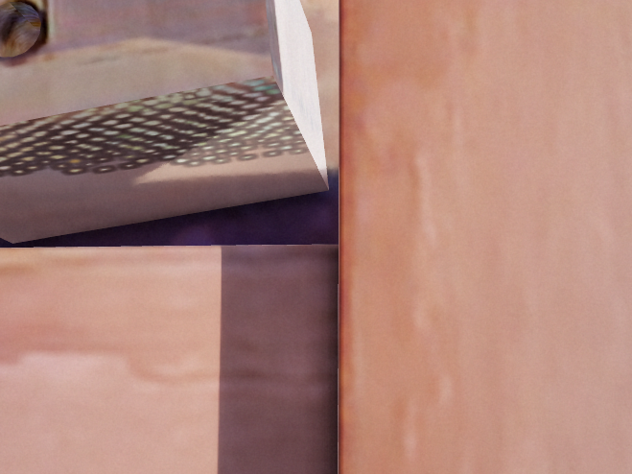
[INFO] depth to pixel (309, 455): 15.5 cm
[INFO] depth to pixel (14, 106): 23.6 cm
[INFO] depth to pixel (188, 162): 27.9 cm
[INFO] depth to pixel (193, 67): 23.2 cm
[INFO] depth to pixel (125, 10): 23.7 cm
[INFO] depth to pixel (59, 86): 23.5 cm
